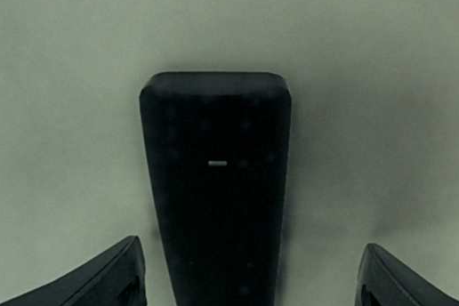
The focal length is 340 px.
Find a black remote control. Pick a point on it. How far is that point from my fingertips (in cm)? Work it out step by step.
Where the fingertips would meet: at (249, 262), depth ≈ 9.3 cm
Black remote control: at (210, 237), depth ≈ 8.7 cm
Forward = object depth − fingertip depth = 8.7 − 9.3 = -0.6 cm
Right of the fingertips ≈ -1.0 cm
Down from the fingertips ≈ -1.0 cm
Total distance = √(forward² + right² + down²) = √((-0.6)² + (-1.0)² + (-1.0)²) = 1.5 cm
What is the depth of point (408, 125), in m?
0.088
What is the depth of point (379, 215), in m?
0.102
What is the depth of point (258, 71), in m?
0.082
